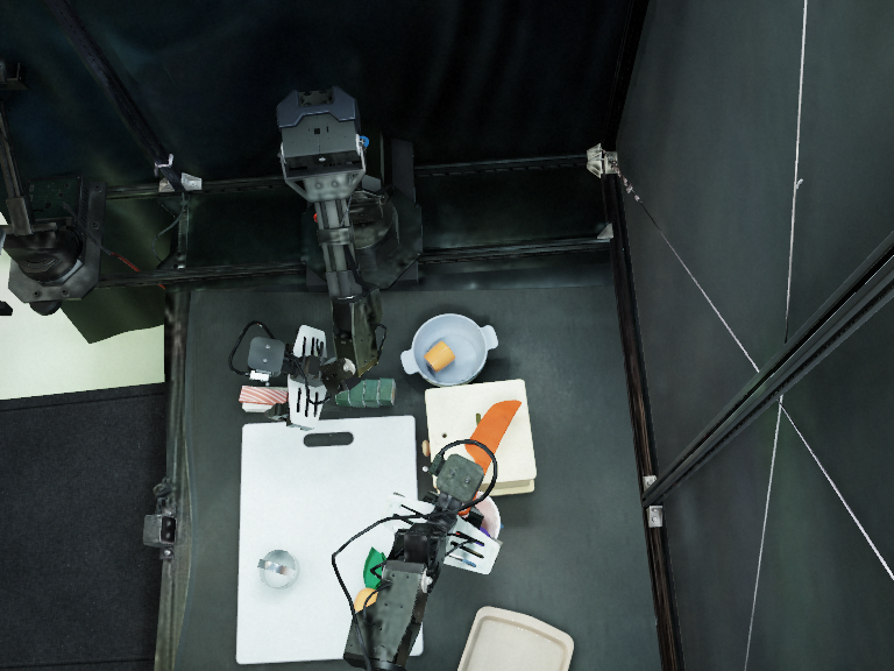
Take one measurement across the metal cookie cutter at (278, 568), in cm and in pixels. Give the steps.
Physical span ≈ 6.0 cm
Opposite edges: (265, 555), (293, 583)
Span in pixels = sqrt((293 - 265)^2 + (583 - 555)^2) = 40 px
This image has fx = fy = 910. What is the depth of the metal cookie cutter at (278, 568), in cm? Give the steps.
Distance from the camera = focal length * physical span / span in pixels = 910 * 6.0 / 40 = 136.5 cm
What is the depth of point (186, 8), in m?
1.30
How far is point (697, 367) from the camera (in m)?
1.09
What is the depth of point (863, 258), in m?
0.62
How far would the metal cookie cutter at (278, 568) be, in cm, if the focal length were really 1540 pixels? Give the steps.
Distance from the camera = focal length * physical span / span in pixels = 1540 * 6.0 / 40 = 231.0 cm
